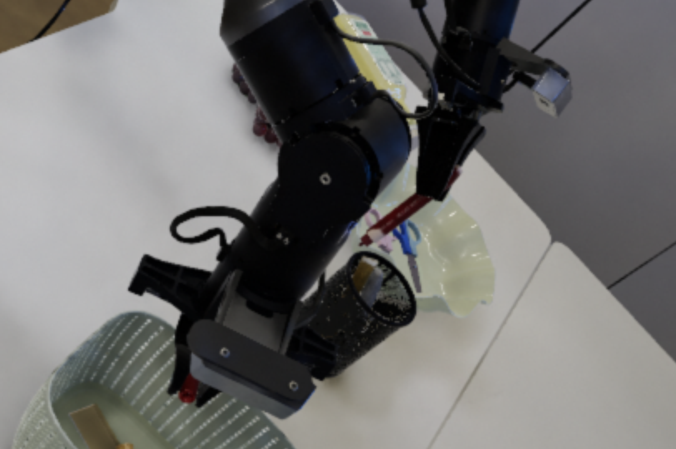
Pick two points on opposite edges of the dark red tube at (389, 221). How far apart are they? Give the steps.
True size ~ 7.2 cm
Endpoints: (358, 246), (423, 196)
Apparent size = sqrt((423 - 358)**2 + (246 - 196)**2) = 82 px
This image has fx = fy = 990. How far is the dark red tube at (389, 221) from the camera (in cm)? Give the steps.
Distance from the camera = focal length * true size / apparent size = 990 * 7.2 / 82 = 86.9 cm
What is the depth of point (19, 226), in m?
0.856
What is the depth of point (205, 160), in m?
1.058
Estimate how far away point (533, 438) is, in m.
1.129
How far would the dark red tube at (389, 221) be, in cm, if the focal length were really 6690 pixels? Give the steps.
Distance from the camera = focal length * true size / apparent size = 6690 * 7.2 / 82 = 587.4 cm
